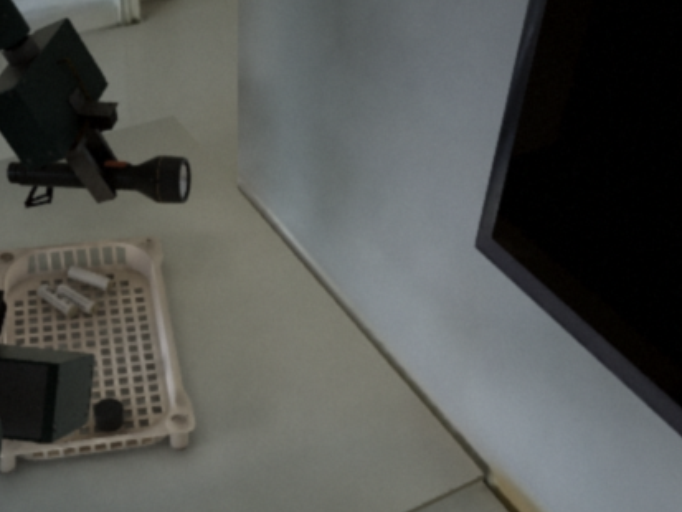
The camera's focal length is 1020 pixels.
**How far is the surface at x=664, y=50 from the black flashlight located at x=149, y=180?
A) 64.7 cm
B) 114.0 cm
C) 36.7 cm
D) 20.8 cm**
A

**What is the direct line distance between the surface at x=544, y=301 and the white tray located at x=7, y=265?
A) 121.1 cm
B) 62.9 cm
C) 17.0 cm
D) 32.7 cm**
B

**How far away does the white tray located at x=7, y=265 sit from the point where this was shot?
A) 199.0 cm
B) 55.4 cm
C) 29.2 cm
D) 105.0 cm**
D

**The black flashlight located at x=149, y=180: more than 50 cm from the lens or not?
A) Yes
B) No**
A

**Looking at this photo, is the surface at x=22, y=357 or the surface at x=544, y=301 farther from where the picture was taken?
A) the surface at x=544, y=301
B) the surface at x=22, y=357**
A

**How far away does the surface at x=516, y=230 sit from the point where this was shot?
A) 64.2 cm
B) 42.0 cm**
A

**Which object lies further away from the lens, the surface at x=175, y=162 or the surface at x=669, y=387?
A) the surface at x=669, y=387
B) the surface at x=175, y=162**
B

